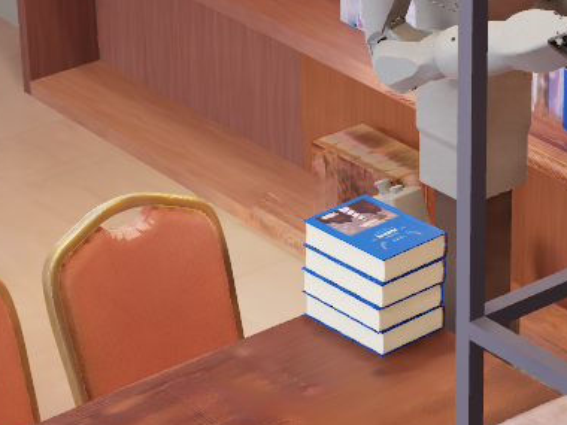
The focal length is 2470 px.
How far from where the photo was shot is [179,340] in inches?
186.32

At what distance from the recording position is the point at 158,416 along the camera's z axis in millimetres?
4226

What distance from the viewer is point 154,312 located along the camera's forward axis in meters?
4.694

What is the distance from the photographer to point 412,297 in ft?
14.400

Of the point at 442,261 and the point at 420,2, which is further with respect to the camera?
the point at 420,2

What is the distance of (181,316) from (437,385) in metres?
0.646

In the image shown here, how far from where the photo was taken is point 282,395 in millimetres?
4277

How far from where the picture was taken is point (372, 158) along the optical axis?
622.8cm

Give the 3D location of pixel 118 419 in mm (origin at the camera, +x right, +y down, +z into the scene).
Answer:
(-281, 354, 4221)

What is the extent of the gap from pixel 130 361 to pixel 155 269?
18.2 cm

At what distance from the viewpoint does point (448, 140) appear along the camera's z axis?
4.914 meters

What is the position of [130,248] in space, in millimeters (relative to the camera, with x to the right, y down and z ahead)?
(-288, 67, 4660)

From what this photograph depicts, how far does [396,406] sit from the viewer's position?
4.236m

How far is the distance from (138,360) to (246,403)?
1.553 feet

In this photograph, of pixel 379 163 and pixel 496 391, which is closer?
pixel 496 391

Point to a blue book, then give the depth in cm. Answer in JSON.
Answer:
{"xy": [421, 279], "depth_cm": 438.2}

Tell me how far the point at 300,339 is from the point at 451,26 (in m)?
0.745

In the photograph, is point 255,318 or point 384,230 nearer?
point 384,230
